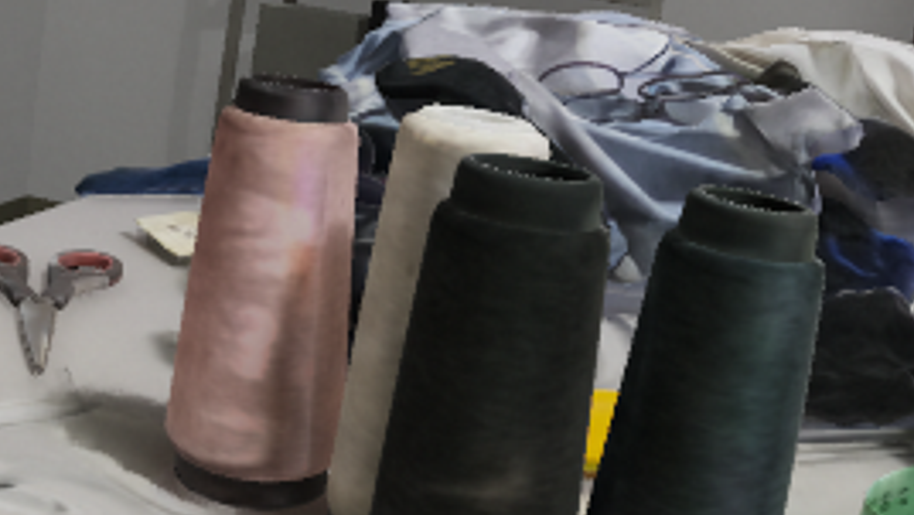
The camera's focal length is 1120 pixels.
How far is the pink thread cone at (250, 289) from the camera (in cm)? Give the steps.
Real size ≈ 4.6 cm
Endpoints: (187, 280), (347, 304)
Apparent size = √((347 - 187)² + (304 - 280)²) = 162 px
Distance from the camera = focal length × real size / apparent size = 1120 × 4.6 / 162 = 31.8 cm
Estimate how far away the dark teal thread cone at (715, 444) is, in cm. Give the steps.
Real size ≈ 4.3 cm
Endpoints: (611, 424), (794, 460)
Apparent size = √((794 - 611)² + (460 - 424)²) = 187 px
Distance from the camera = focal length × real size / apparent size = 1120 × 4.3 / 187 = 25.8 cm
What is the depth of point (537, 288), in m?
0.22
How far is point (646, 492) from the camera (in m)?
0.24
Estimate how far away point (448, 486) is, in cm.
22.3
